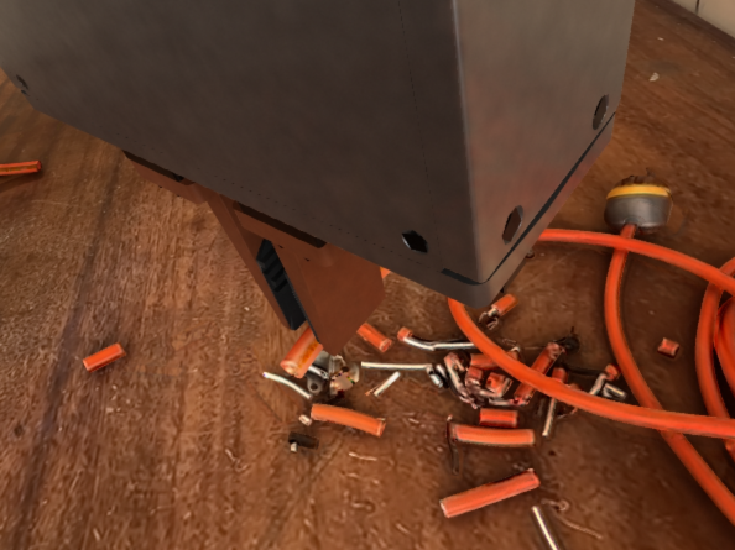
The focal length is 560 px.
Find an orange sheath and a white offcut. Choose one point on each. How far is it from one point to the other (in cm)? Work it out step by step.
Orange sheath: pixel (465, 497), depth ≈ 23.6 cm
White offcut: pixel (554, 544), depth ≈ 22.4 cm
Gap in the image plane ≈ 3.6 cm
Depth gap = 23.6 − 22.4 = 1.2 cm
Total distance = √(gap in the image plane² + depth gap²) = √(3.6² + 1.2²) = 3.8 cm
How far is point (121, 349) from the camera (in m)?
0.306
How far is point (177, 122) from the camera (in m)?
0.100
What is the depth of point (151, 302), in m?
0.339
